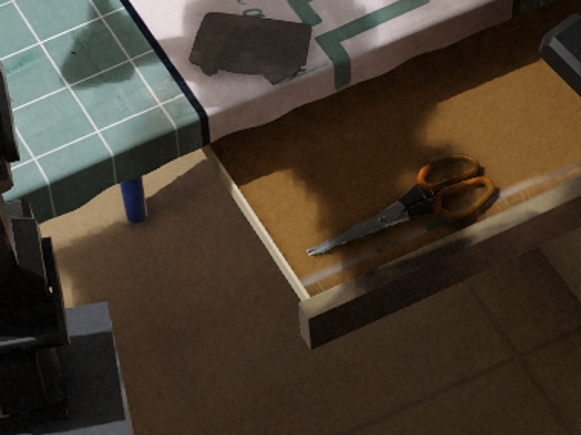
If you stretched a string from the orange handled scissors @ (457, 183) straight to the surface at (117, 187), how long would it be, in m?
0.94 metres
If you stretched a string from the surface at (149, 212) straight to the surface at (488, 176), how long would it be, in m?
0.90 metres
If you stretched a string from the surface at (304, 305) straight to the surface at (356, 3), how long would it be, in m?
0.27 metres
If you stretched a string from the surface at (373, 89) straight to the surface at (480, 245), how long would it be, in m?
0.20 metres
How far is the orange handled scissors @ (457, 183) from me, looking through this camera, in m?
1.85 metres
